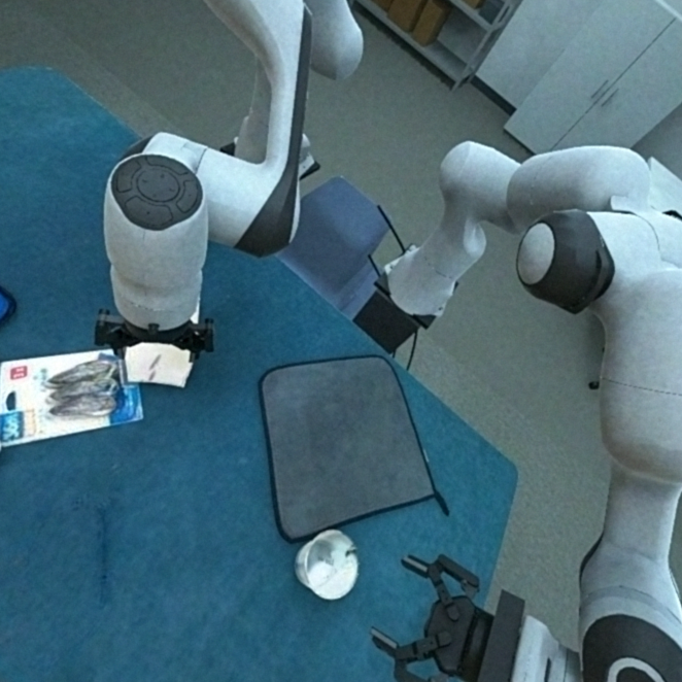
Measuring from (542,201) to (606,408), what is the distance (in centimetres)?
28.0

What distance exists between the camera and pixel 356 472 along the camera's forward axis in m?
0.712

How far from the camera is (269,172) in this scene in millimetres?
413

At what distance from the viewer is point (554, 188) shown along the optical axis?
1.549 ft

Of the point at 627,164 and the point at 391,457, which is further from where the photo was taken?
the point at 391,457

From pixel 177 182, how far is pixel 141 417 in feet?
1.393

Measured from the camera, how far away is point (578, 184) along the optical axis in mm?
439

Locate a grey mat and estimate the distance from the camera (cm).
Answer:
(354,461), 72.0 cm

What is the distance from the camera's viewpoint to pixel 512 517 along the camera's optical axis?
5.288ft

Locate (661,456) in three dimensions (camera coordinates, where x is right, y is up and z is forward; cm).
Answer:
(27.9, -10.0, 33.4)

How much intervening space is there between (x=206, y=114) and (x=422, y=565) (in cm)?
226.0

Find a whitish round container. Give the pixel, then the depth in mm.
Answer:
(326, 573), 620 mm

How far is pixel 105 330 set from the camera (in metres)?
0.499

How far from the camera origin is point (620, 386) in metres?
0.354

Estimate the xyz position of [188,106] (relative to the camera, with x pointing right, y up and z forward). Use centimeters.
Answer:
(-79.1, 121.7, 201.0)

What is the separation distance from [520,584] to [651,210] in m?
1.539

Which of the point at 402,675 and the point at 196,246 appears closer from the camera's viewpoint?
the point at 196,246

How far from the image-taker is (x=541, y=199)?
1.638ft

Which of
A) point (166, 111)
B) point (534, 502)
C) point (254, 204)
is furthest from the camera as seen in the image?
point (166, 111)
